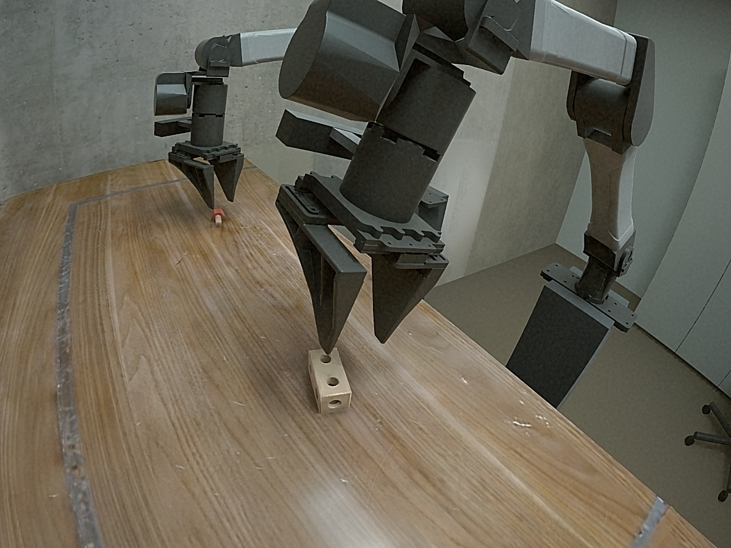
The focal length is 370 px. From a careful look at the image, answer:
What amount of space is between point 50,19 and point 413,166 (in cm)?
107.2

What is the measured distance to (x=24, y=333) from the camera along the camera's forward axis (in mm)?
335

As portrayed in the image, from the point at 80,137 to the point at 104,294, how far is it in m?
0.672

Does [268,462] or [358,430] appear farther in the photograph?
[358,430]

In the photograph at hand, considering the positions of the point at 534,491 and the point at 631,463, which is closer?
the point at 534,491

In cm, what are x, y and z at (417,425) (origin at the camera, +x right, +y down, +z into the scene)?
(5.1, 14.8, 33.6)

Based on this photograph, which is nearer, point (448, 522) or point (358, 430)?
point (448, 522)

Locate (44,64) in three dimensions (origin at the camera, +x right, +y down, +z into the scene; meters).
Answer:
(-0.841, -0.549, 0.583)

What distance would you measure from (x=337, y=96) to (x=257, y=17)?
1002 mm

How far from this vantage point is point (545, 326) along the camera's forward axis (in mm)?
603

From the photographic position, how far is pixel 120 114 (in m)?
0.795

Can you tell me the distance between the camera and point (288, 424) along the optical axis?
0.320 metres

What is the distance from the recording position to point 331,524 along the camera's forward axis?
0.799ft

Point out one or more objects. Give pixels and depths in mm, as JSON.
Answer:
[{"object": "wooden block", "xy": [329, 380], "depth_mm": 340}]

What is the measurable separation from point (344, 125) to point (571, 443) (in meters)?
0.396

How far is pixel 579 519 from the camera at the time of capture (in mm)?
246

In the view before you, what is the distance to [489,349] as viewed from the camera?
1703mm

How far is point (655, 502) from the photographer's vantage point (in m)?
0.247
